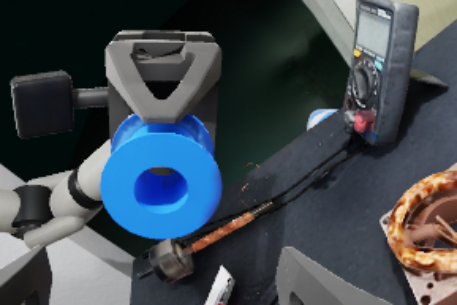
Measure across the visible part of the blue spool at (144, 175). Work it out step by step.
True size ~ 4.8 cm
Opposite edges: (101, 175), (219, 175)
Size in pixels = 219 - 101 = 118 px
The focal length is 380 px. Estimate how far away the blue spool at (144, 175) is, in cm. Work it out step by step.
Distance = focal length * true size / size in pixels = 380 * 4.8 / 118 = 15.5 cm
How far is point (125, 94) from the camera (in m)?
0.18
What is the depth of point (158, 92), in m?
0.25
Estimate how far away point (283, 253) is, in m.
0.11
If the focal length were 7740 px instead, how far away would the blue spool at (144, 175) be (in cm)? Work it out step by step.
Distance = focal length * true size / size in pixels = 7740 * 4.8 / 118 = 314.8 cm
